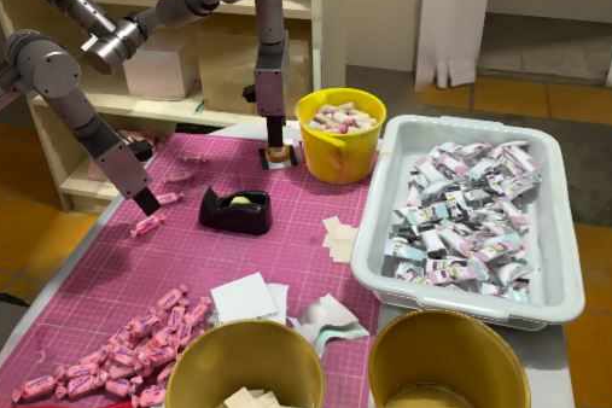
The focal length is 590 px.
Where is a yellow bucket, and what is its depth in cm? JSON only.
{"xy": [349, 161], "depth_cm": 98.9}
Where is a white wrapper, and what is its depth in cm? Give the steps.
Location: (246, 303)
Opposite edges: (216, 309), (269, 291)
Span in pixels = √((269 − 216)² + (309 − 291)²) = 56 px
Physical span ≈ 6.7 cm
Distance from the camera = focal length × physical span ÷ span in pixels = 590 × 6.7 ÷ 56 = 70.6 cm
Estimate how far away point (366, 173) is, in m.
1.035
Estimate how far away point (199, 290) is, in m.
0.834
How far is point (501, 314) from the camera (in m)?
0.707
